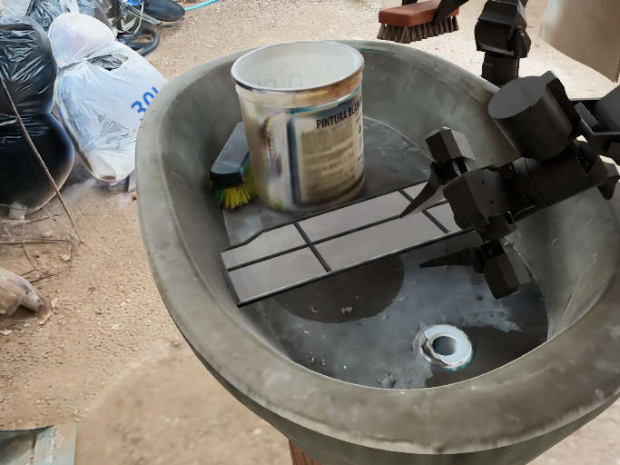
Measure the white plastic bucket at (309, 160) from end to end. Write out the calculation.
Actual size ≈ 25.3 cm
Endpoints: (297, 40), (297, 213)
Size in pixels = 213 − 40 = 173 px
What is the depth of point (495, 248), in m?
0.610
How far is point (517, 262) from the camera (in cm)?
60.5
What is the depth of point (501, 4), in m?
1.036
